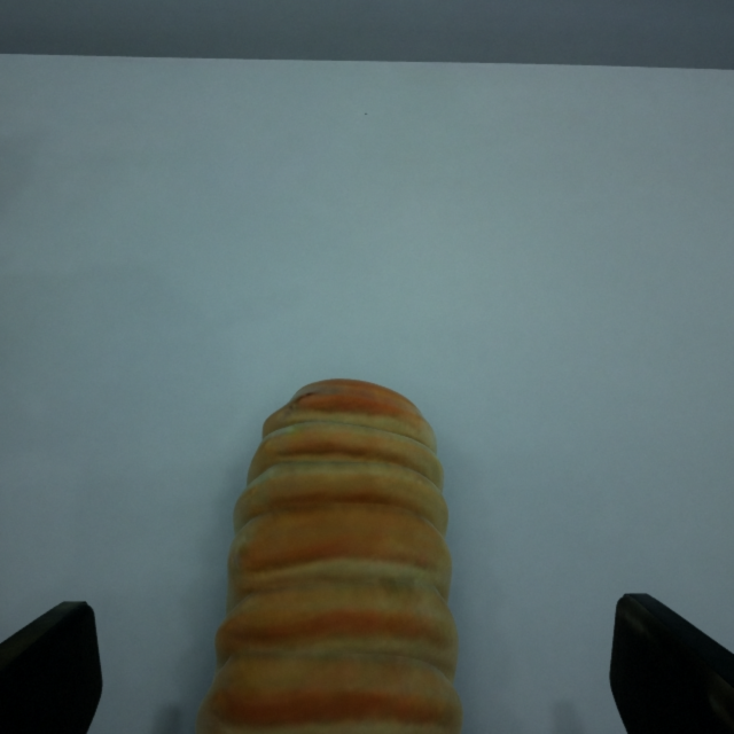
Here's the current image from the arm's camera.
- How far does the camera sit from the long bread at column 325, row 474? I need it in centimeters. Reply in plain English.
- The z-distance from the camera to the long bread at column 325, row 474 is 17 cm.
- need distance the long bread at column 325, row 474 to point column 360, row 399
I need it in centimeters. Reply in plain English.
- Point column 360, row 399 lies at a distance from the long bread at column 325, row 474 of about 3 cm.
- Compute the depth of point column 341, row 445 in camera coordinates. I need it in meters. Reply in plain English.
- Looking through the camera, point column 341, row 445 is about 0.18 m away.
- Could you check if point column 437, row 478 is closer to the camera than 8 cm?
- No.
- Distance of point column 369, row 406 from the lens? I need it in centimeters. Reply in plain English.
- Point column 369, row 406 is at a depth of 19 cm.
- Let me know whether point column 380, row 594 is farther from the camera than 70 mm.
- Yes.
